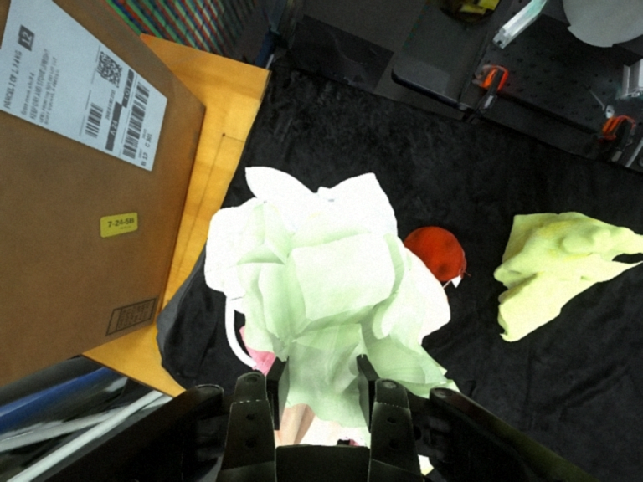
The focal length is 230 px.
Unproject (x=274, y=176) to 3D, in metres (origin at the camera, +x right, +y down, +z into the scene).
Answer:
(-0.076, -0.103, 0.374)

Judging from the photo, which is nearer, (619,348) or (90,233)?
(90,233)

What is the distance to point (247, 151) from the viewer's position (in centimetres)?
39.0

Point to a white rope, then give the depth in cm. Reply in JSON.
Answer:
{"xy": [229, 335], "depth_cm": 37.6}

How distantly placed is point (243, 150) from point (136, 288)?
0.895ft

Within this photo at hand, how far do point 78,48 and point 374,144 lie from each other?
35.6 cm

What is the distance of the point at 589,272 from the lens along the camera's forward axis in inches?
11.39

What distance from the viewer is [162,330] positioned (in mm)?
394

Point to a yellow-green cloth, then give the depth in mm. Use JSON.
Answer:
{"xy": [549, 264], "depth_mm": 300}

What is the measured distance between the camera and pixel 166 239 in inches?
15.37

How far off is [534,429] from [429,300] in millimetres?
265

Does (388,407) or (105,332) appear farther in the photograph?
(105,332)

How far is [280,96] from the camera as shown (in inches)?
15.55

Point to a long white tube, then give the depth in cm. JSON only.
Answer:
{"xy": [153, 395], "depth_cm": 78.8}

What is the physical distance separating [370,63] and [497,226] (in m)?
1.33

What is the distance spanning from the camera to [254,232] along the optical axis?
0.522 feet

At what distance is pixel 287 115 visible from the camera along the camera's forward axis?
15.45 inches

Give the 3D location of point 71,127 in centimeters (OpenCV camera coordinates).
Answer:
(-24.6, -11.2, 23.0)

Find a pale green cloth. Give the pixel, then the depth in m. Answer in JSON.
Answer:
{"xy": [357, 289], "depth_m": 0.137}

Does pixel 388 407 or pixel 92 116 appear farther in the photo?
pixel 92 116

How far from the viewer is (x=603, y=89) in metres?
0.42
